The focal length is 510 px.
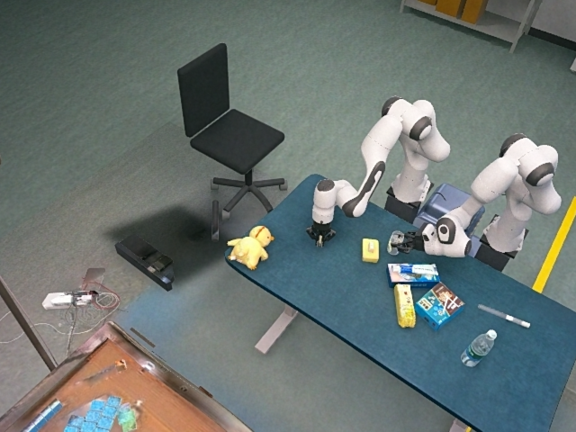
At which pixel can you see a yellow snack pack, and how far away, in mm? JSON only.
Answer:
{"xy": [407, 309], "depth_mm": 2090}

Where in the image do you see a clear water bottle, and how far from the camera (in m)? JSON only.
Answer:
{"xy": [477, 352], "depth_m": 1.897}

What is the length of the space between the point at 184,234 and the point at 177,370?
0.919 meters

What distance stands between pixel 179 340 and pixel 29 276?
1007mm

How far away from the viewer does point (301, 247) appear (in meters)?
2.337

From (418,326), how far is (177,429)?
3.306 ft

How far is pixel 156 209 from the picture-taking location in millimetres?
3429

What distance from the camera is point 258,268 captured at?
224.6 centimetres

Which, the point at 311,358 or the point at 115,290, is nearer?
the point at 311,358

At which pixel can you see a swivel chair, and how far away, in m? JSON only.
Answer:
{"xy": [209, 76], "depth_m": 3.040}

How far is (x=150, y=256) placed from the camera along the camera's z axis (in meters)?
3.115

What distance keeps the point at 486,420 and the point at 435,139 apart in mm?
1137

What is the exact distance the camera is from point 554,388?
194.8 cm

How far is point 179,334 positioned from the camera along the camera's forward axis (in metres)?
2.838

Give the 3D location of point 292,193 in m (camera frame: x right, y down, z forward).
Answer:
(0.025, -0.110, 2.554)

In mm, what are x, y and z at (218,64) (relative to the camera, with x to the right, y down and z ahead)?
(-414, -901, 3059)

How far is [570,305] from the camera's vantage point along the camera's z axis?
10.129 ft

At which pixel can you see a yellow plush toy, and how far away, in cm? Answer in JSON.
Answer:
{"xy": [258, 236], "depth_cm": 225.7}

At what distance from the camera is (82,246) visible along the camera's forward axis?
3.200 meters

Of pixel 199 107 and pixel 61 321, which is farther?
pixel 199 107

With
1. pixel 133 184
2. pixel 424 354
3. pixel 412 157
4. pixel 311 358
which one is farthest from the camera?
pixel 133 184
